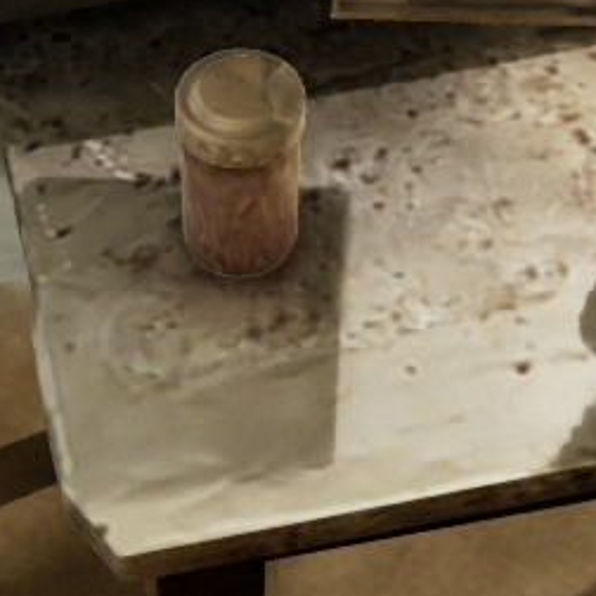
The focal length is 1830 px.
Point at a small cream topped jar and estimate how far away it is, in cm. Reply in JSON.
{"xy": [254, 216], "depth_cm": 68.9}
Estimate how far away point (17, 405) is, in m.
1.588
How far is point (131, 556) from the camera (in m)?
0.659
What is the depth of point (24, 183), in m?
0.756
